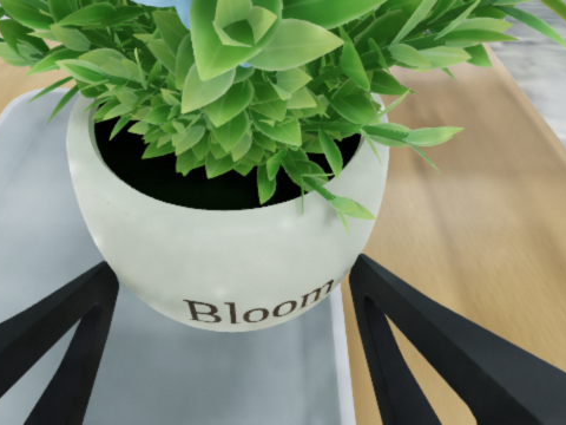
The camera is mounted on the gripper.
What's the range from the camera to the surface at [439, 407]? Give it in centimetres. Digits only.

17.3

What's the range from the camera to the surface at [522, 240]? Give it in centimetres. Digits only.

24.1

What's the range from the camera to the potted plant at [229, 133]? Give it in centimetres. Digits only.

6.1

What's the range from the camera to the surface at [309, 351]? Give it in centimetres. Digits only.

17.1

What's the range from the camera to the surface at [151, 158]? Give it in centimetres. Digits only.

9.3

